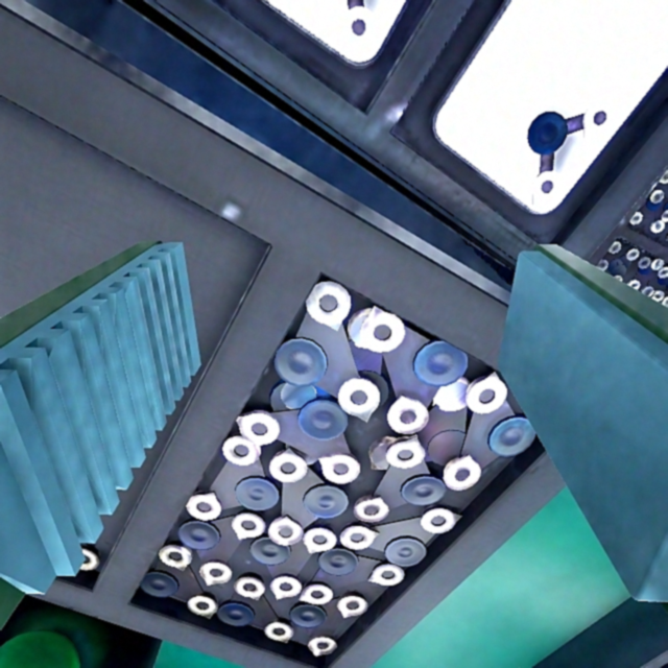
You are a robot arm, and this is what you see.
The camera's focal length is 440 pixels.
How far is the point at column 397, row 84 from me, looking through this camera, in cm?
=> 18.6 centimeters or so.
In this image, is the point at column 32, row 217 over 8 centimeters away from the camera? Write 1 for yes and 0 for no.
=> 1
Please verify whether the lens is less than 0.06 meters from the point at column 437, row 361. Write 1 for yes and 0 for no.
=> 0
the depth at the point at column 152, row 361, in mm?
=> That's 65 millimeters.
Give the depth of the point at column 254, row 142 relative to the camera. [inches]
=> 5.2 inches or so.
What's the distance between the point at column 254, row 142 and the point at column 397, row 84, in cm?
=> 8.8 centimeters
